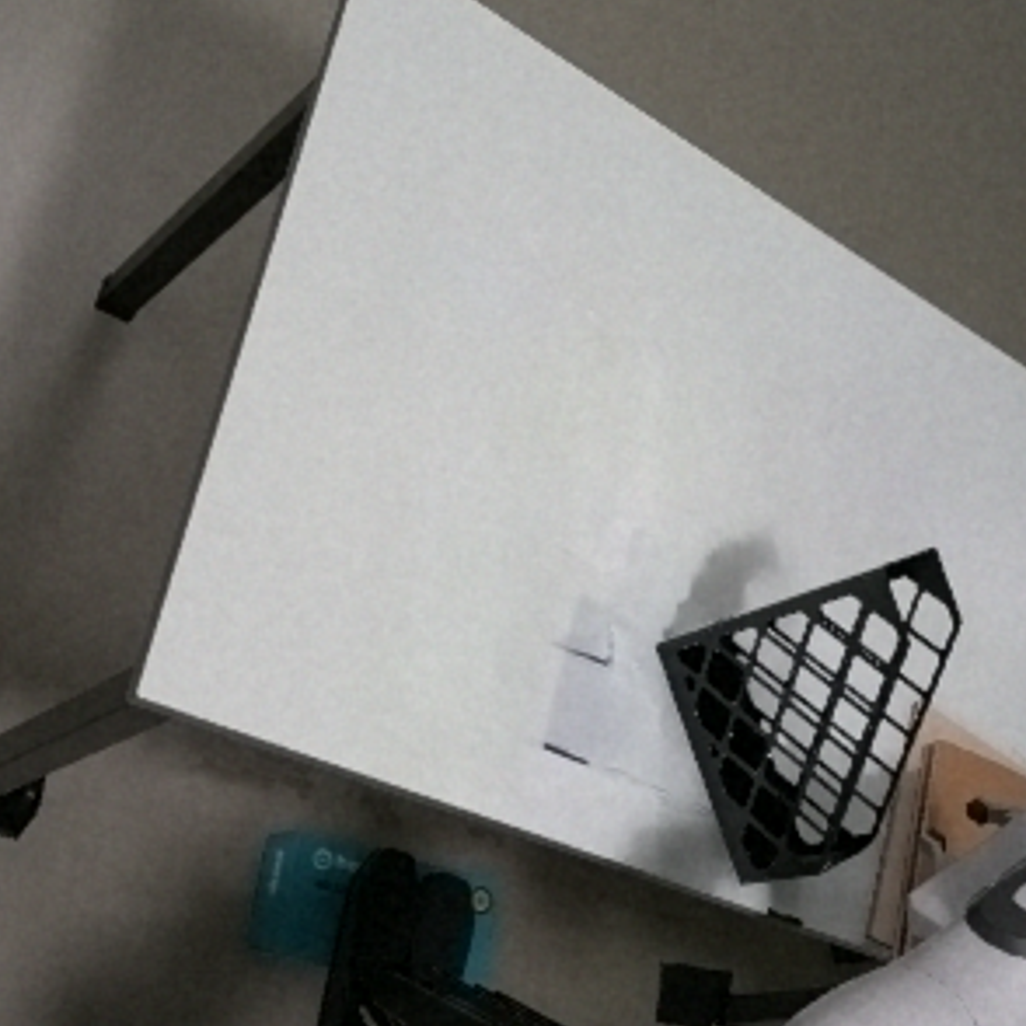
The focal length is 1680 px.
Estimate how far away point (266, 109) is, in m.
2.31
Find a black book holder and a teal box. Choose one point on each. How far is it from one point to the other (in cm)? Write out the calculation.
Black book holder: at (769, 814), depth ≈ 161.1 cm
Teal box: at (294, 905), depth ≈ 204.4 cm
Difference in the image plane ≈ 59.7 cm
Depth difference = 204.4 − 161.1 = 43.3 cm
Straight-line distance = √(difference in the image plane² + depth difference²) = √(59.7² + 43.3²) = 73.7 cm
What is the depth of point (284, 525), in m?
1.35
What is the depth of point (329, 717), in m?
1.33
